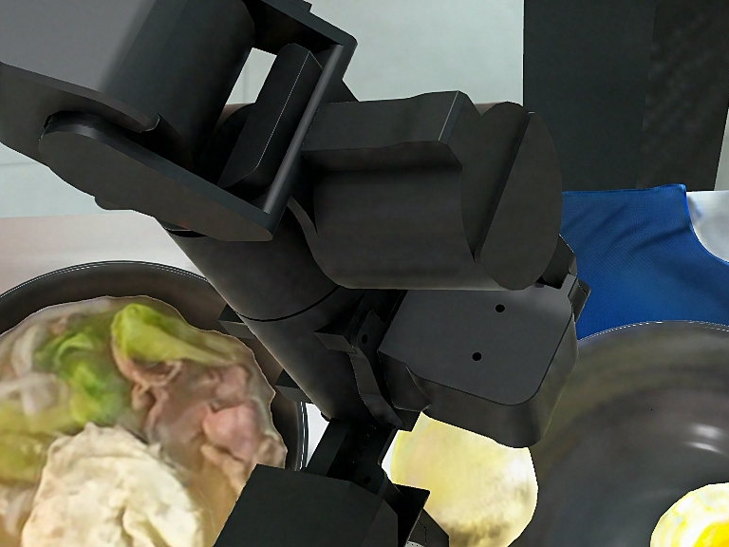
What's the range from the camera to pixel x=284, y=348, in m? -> 0.606 m
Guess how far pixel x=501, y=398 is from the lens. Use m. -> 0.580 m
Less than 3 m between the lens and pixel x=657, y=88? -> Yes
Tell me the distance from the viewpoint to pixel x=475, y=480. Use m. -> 0.692 m
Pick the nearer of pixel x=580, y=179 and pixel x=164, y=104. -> Pixel x=164, y=104
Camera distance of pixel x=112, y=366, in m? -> 0.846 m
